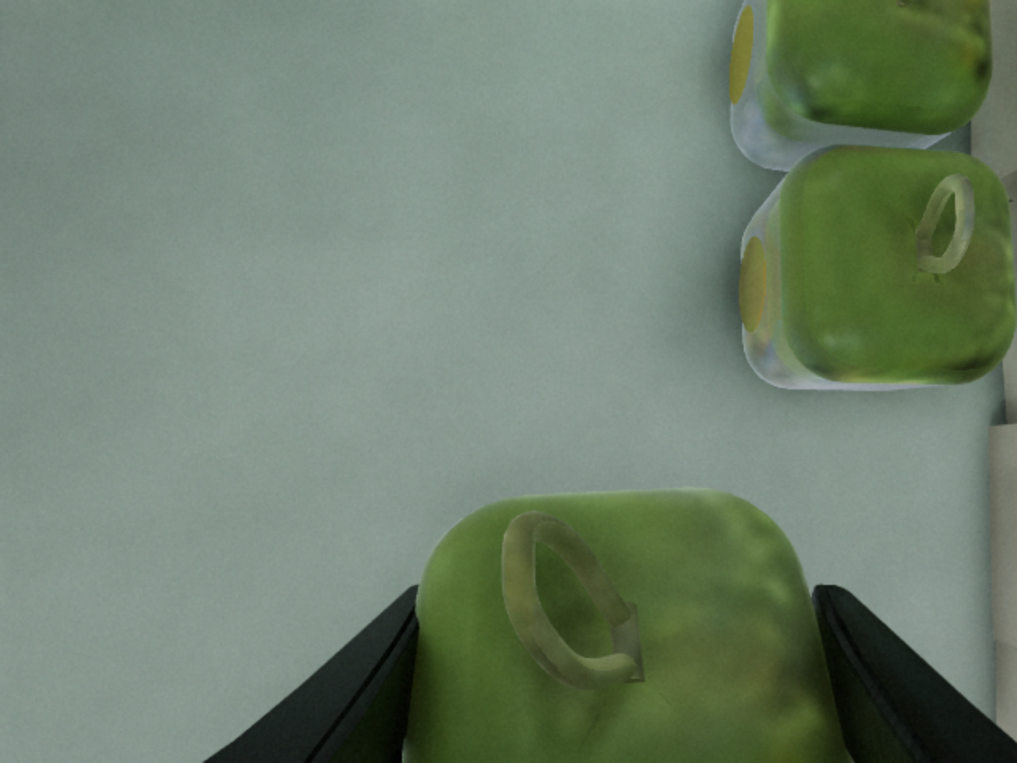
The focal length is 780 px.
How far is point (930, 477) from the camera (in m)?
0.18
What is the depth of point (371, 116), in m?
0.17
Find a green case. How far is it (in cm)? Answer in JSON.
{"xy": [906, 259], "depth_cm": 14.1}
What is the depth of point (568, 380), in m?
0.17
